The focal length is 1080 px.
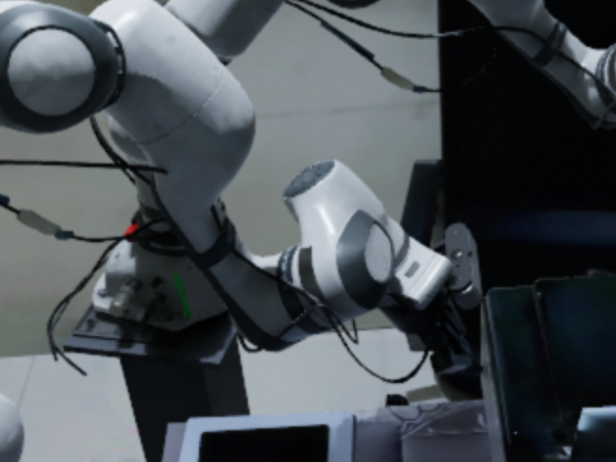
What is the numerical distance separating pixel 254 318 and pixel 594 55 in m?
0.592

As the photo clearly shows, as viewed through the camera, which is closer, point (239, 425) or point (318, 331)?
point (318, 331)

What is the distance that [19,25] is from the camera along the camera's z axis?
85.0cm

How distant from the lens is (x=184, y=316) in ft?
5.091

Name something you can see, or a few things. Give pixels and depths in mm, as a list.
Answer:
- black smartphone [273,449]: 1339 mm

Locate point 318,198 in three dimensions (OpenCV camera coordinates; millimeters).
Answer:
(11, -35, 1143)

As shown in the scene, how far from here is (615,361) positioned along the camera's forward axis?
1.175m

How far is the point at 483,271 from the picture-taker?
6.548 ft

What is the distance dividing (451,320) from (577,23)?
884 mm

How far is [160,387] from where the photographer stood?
5.409ft

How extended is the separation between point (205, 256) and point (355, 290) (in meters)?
0.158

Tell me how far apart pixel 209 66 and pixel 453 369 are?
0.505 m

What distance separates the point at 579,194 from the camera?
196.9 centimetres

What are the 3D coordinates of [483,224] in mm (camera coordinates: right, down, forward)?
(325, -12, 1980)

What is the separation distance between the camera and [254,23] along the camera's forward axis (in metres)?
1.325

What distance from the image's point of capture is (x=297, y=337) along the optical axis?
116.0 cm

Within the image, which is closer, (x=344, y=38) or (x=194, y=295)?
(x=344, y=38)

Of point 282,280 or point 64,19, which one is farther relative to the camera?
point 282,280
